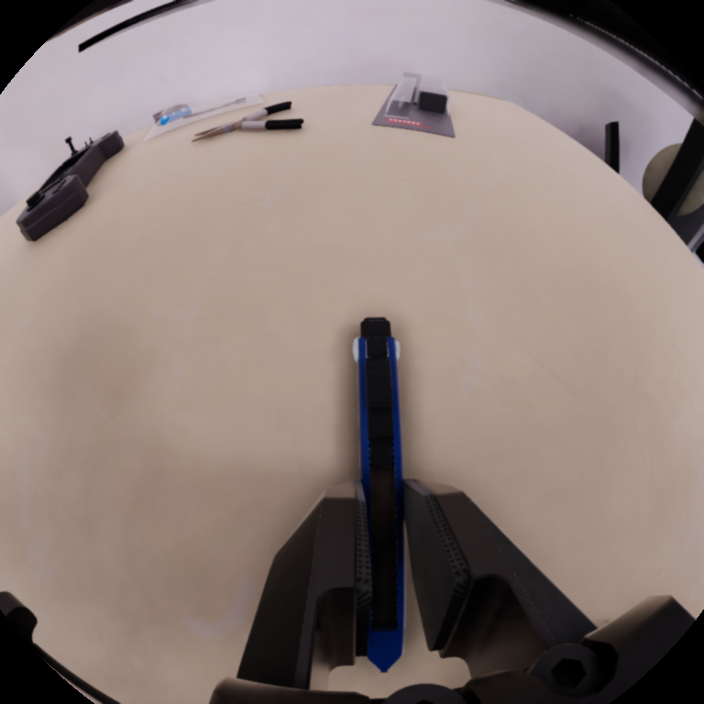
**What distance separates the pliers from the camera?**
0.251 metres

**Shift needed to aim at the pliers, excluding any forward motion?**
left by 0.123 metres; up by 0.283 metres

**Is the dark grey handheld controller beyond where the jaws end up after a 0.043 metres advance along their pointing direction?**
yes

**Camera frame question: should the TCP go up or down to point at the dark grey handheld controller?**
up

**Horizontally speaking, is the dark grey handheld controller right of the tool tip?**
no

